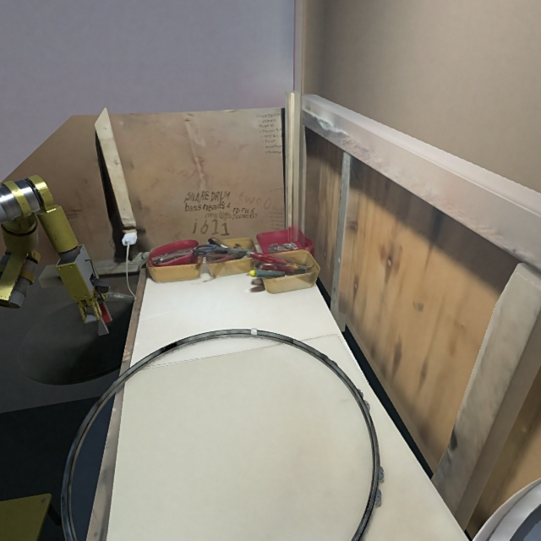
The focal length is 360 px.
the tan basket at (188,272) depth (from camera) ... 4 ft
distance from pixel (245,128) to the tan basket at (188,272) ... 2 ft
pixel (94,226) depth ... 4 ft
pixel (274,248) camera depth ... 4 ft
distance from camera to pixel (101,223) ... 4 ft
